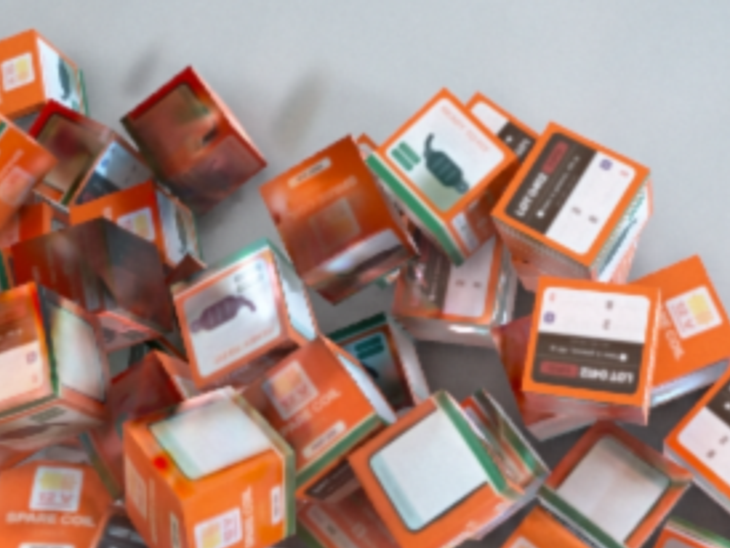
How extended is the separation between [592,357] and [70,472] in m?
0.241

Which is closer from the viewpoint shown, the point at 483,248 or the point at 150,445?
the point at 150,445

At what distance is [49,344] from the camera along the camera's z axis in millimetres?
395

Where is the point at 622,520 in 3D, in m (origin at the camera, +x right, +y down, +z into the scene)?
(0.109, 0.104, 0.396)

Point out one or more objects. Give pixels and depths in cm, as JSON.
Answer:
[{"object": "closed box", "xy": [6, 397], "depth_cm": 39.1}]

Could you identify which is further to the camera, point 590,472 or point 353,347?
point 353,347

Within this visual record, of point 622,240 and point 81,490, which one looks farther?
point 81,490

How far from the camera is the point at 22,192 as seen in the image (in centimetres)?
53.5

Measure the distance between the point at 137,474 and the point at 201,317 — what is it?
0.259 feet

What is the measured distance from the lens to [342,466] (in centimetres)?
40.0

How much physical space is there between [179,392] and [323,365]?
66mm

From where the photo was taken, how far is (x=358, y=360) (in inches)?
17.90

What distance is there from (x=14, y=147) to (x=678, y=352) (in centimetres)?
34.2

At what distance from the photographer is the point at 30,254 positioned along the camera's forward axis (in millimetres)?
468

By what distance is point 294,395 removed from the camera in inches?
15.96

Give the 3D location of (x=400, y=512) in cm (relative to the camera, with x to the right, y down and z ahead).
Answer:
(1.4, 9.4, 37.7)

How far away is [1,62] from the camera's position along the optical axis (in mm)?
575

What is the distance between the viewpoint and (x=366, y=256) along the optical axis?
1.430 feet
